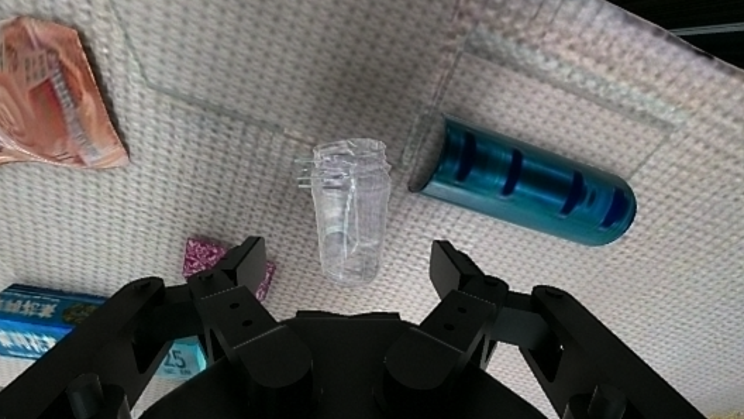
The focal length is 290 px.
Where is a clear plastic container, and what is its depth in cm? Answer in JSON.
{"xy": [345, 172], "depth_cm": 19.4}
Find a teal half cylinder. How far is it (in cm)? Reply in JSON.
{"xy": [538, 181], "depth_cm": 21.5}
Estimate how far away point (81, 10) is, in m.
0.20
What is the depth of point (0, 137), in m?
0.22
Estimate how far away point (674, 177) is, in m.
0.25
